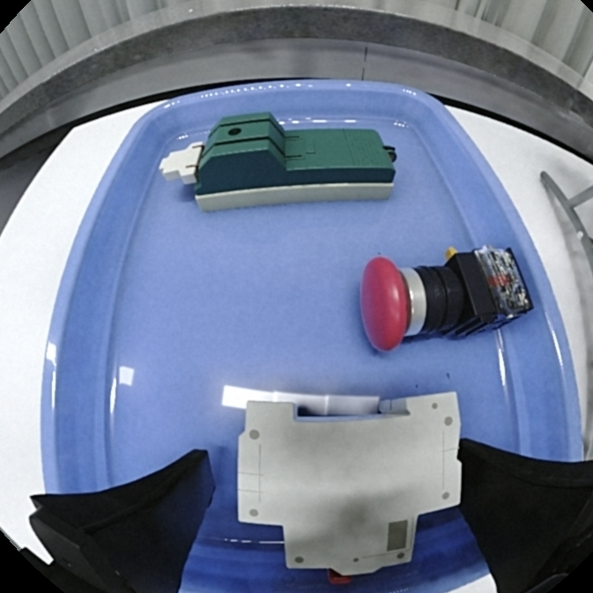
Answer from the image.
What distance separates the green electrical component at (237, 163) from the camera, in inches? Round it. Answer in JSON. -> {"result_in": 5}
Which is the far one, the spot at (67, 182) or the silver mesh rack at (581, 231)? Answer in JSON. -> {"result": "spot at (67, 182)"}
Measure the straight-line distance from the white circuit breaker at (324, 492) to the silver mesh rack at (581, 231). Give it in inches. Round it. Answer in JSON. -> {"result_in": 10}
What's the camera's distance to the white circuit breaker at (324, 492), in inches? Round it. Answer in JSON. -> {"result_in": 3}
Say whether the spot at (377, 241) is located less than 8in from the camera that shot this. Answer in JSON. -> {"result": true}
